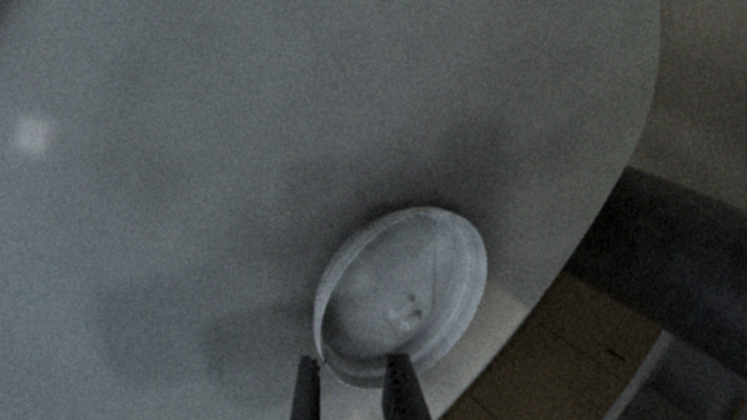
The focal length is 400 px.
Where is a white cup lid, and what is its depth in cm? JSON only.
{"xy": [426, 290], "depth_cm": 20.1}
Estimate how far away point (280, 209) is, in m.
0.152
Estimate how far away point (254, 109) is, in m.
0.134
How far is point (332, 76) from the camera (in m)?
0.141
